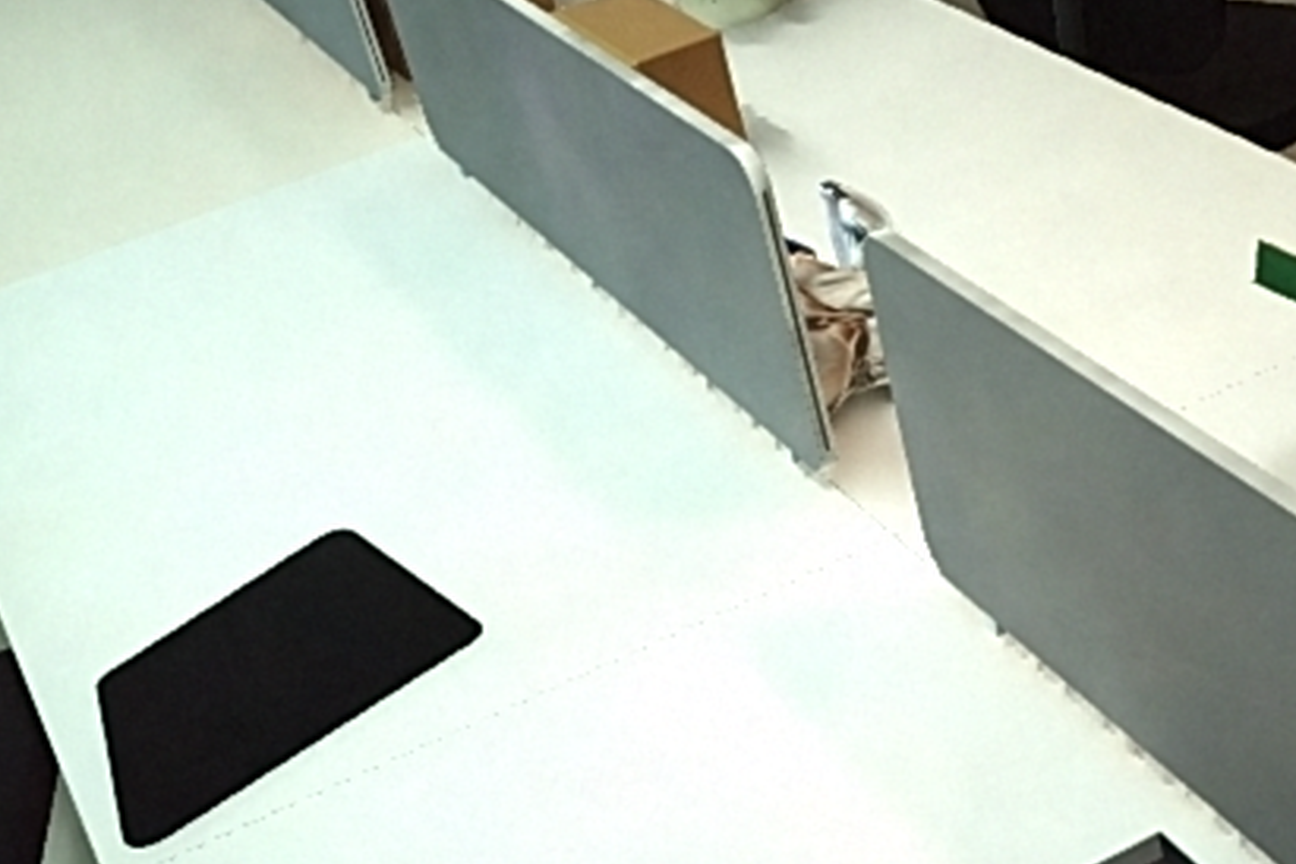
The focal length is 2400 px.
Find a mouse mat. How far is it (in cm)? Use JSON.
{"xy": [231, 729], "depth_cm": 207.1}
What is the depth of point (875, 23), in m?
3.256
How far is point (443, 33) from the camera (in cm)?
282.2
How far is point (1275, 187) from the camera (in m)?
2.593
